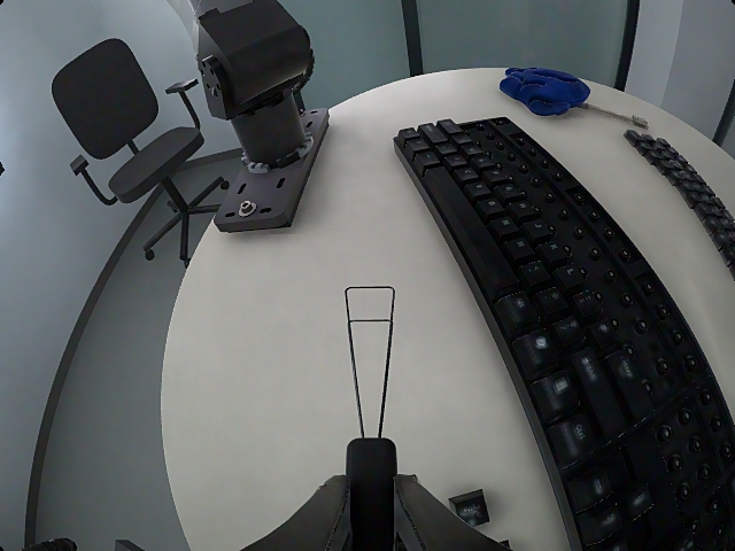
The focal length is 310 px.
**Question:** Give the along-axis distance from the fingertip plane to the blue cloth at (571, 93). (Unit: inches) Reply in plain English.
**Answer:** Looking down the gripper's axis, the fingertips are behind the blue cloth by 9.1 inches.

**Question:** Relative to the gripper, how far over to the left or right is the black keyboard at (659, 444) in inches? Reply in plain English.
**Answer:** The side offset from the fingertips to the black keyboard works out to 6.0 inches to the right.

**Question:** Lateral shift needed to align the end effector with the blue cloth in inches? Reply in plain English.
**Answer:** With respect to the gripper tips, the lateral displacement of the blue cloth is 9.8 inches to the right.

**Question:** Can you tell how far the black keyboard is from the camera in inches? Reply in plain English.
**Answer:** Measured from the camera, the black keyboard is 3.8 inches away.

